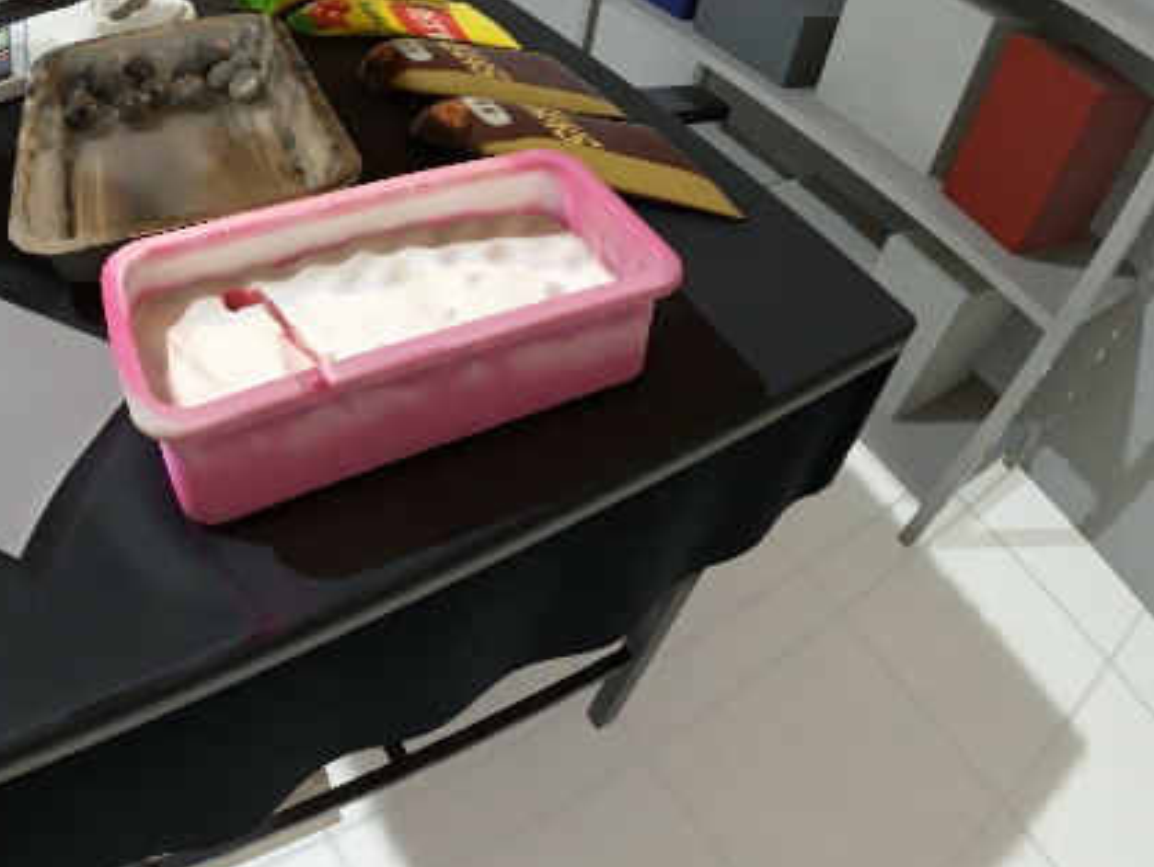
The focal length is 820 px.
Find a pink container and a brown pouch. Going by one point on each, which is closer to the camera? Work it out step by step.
Pink container: pixel (512, 305), depth ~ 41.9 cm
Brown pouch: pixel (688, 186), depth ~ 58.0 cm
Depths: 41.9 < 58.0
Closer to the camera: pink container
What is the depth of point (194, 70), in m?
0.59
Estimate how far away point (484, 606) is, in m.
0.42
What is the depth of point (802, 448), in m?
0.55
